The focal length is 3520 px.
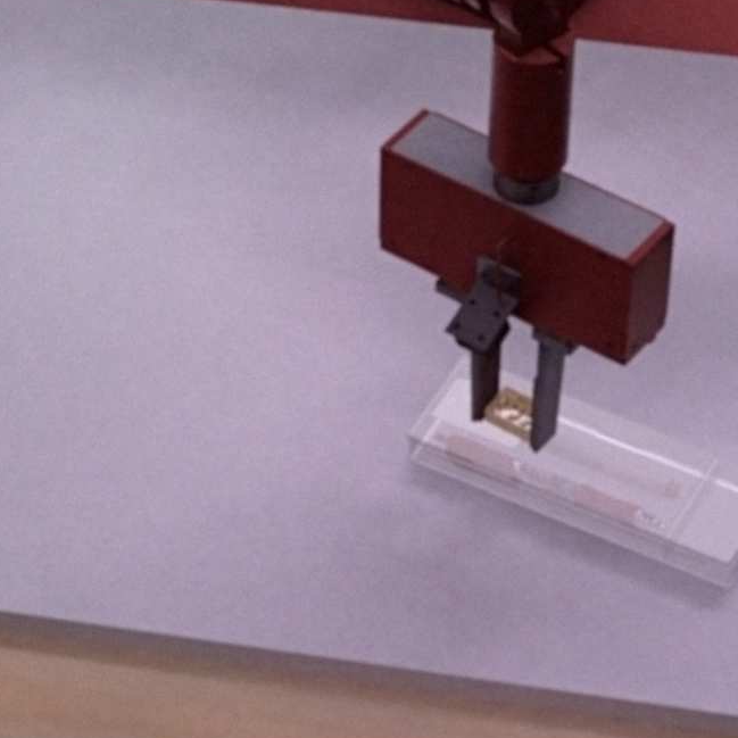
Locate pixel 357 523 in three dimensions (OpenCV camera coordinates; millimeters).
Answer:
(-7, 89, 2025)

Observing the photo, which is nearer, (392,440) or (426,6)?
(392,440)

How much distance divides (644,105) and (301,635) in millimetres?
454

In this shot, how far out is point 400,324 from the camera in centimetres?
212.1

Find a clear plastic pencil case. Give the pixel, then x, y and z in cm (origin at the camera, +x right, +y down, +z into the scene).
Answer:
(685, 531), at (17.7, 9.1, 197.2)

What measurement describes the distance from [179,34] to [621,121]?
0.980 feet

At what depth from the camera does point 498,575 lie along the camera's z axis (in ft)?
6.541

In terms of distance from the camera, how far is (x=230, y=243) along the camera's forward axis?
2.172 meters

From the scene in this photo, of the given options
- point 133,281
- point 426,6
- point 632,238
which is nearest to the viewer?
point 632,238

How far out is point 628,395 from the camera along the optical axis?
2.073m

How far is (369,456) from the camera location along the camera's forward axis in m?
2.056

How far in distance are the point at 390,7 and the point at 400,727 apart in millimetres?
1041

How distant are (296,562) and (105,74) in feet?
1.379

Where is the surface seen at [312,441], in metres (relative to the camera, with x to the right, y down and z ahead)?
(-0.033, 0.043, 2.066)

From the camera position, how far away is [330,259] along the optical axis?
2.158 meters

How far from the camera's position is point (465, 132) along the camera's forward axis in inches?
75.33

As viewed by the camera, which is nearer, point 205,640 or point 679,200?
point 205,640

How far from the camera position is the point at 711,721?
6.336 ft
